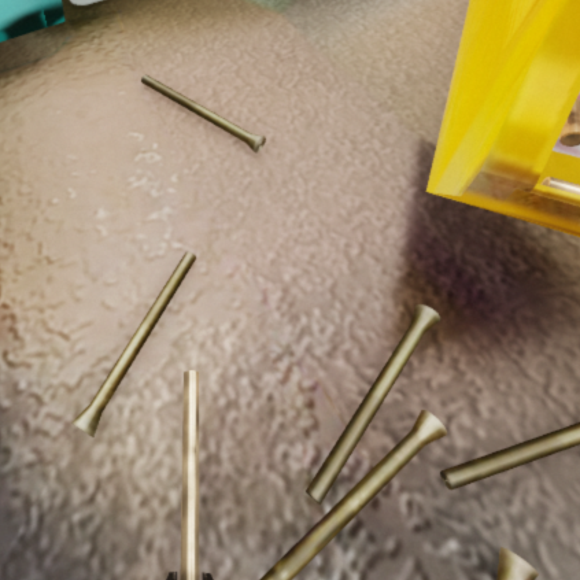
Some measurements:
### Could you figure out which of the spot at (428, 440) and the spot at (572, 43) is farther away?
the spot at (428, 440)

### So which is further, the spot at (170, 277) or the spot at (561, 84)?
the spot at (170, 277)

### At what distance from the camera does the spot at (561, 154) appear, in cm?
21 cm

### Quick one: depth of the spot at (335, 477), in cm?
15 cm

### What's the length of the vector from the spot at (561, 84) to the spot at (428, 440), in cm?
10 cm

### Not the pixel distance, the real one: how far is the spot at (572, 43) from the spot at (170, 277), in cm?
13 cm

